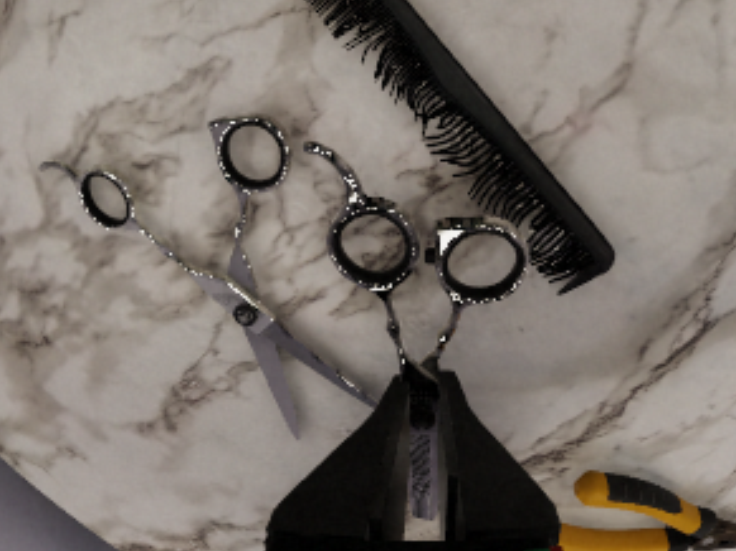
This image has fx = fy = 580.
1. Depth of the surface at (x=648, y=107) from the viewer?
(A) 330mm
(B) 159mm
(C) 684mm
(B)
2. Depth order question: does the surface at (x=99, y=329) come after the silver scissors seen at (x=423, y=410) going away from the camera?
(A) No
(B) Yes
(B)
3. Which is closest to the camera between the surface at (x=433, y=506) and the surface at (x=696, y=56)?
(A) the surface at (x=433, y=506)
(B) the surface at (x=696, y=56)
(B)
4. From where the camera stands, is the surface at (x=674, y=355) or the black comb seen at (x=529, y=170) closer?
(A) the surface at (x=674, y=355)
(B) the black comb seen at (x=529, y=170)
(B)
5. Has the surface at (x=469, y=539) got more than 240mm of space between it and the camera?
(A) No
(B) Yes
(A)
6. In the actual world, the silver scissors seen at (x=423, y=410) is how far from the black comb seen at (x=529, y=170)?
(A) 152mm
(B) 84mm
(B)
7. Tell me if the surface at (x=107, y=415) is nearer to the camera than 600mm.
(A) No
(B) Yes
(B)
